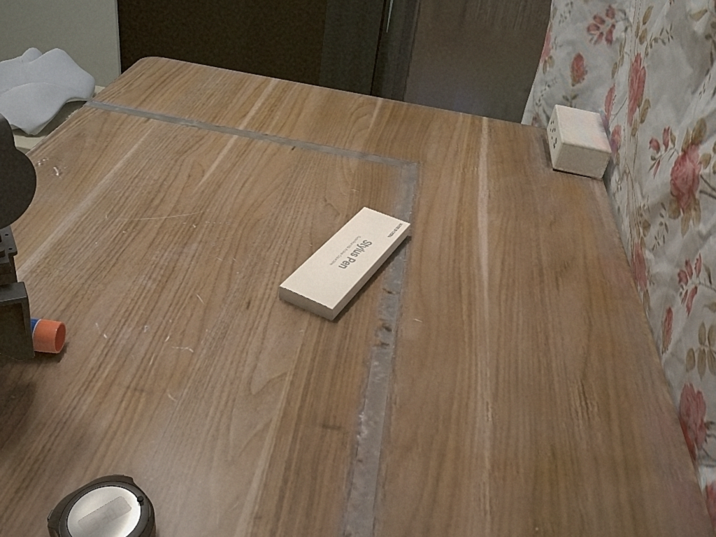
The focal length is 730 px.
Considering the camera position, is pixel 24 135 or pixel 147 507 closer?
pixel 147 507

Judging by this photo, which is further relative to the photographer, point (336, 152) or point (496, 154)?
point (496, 154)

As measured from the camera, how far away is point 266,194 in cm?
87.6

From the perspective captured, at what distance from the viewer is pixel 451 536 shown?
1.706 feet

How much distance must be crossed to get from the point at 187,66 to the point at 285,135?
275 mm

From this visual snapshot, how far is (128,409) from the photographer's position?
1.890ft

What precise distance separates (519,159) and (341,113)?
0.274 metres

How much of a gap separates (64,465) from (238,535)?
0.139 meters

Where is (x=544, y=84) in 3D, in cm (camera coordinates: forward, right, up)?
(122.0, 31.3, 30.9)

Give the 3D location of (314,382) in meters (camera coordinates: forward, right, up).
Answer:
(0.628, -0.037, -0.099)

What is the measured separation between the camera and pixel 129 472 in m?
0.528

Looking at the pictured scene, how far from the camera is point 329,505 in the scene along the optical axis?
528 mm

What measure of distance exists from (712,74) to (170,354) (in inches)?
21.06

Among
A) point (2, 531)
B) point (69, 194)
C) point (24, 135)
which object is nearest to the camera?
point (2, 531)

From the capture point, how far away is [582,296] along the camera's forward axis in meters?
0.788

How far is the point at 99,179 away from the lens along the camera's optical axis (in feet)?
2.801

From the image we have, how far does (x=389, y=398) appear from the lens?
62.4 centimetres
